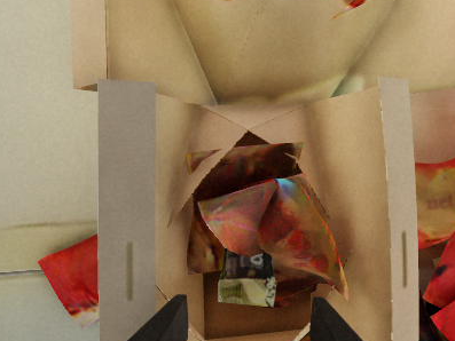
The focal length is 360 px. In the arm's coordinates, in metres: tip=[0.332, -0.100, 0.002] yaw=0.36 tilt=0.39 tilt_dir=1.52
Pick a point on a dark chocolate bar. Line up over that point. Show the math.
Dark chocolate bar: at (255, 278)
Where the gripper would land: (231, 253)
Offset right in the image ≈ 0.012 m
Offset up in the image ≈ -0.012 m
Image right, in the arm's axes = (cos(yaw), sin(yaw)) = (cos(0.36), sin(0.36)) = (0.936, 0.352)
Image up, in the arm's axes = (-sin(yaw), cos(yaw)) = (-0.352, 0.936)
Move = offset right * image right + offset up * image up = 0.012 * (0.936, 0.352) + (-0.012) * (-0.352, 0.936) = (0.015, -0.007) m
Goal = tip + move = (0.332, -0.100) + (0.015, -0.007) = (0.347, -0.107) m
Length of the move = sqrt(0.015^2 + (-0.007)^2) = 0.017 m
Lined up before the move (within 0.02 m)? 0.017 < 0.02, so yes
